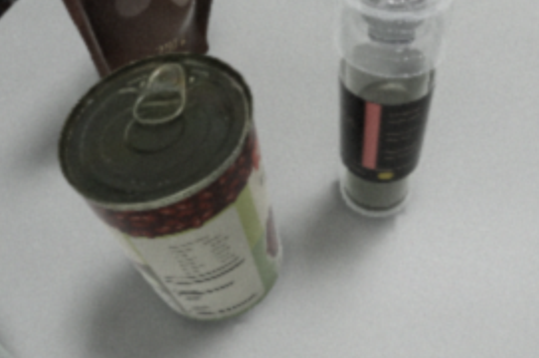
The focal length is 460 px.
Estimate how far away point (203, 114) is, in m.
0.164
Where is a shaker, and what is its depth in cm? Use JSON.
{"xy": [388, 46], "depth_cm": 16.0}
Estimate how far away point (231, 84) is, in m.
0.172
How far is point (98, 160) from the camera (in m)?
0.152
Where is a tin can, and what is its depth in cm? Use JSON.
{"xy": [166, 189], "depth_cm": 14.2}
